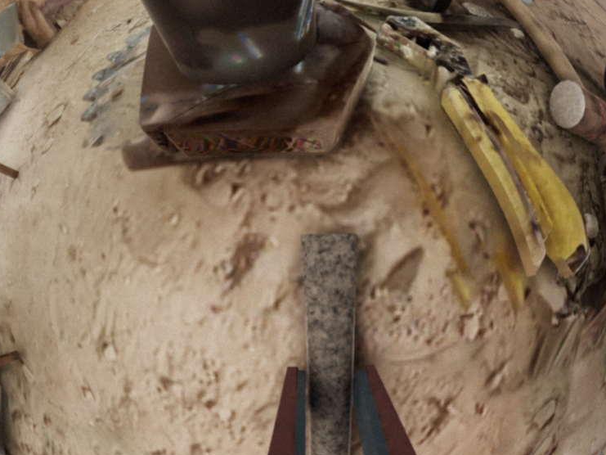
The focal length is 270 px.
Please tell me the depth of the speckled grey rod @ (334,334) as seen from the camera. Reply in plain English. Estimated at 10 cm.
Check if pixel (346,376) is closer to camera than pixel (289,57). Yes.
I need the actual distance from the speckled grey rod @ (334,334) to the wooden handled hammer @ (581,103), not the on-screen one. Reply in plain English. Close to 25 cm.
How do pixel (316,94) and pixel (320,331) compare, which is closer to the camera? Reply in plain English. That's pixel (320,331).
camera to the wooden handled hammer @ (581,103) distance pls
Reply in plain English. The wooden handled hammer @ (581,103) sits about 11 cm away.
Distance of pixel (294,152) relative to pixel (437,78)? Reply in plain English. Estimated: 10 cm.
